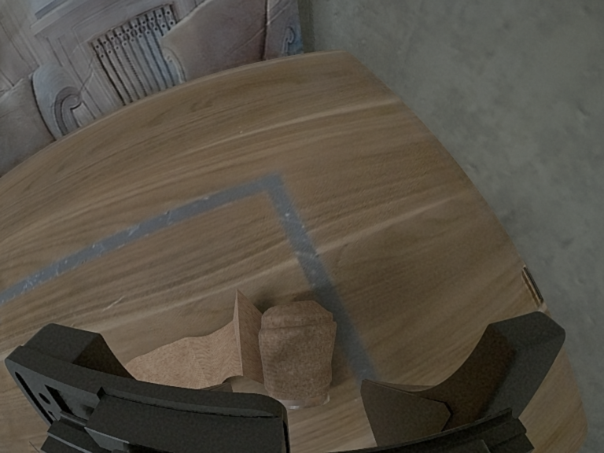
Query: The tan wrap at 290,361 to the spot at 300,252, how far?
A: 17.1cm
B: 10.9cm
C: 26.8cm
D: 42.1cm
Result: B: 10.9cm
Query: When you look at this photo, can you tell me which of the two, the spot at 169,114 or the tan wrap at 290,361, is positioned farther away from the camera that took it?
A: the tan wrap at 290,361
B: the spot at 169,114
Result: B: the spot at 169,114
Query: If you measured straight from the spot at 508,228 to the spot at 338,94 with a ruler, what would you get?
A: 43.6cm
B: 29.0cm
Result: B: 29.0cm
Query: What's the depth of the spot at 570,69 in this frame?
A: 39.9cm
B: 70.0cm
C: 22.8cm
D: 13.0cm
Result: D: 13.0cm
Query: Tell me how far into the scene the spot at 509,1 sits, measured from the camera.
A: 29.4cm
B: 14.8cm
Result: B: 14.8cm
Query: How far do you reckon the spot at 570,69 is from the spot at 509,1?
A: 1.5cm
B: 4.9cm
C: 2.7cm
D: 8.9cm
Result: D: 8.9cm
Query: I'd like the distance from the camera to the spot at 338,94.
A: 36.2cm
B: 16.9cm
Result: A: 36.2cm
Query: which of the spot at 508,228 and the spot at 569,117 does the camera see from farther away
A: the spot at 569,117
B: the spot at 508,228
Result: B: the spot at 508,228
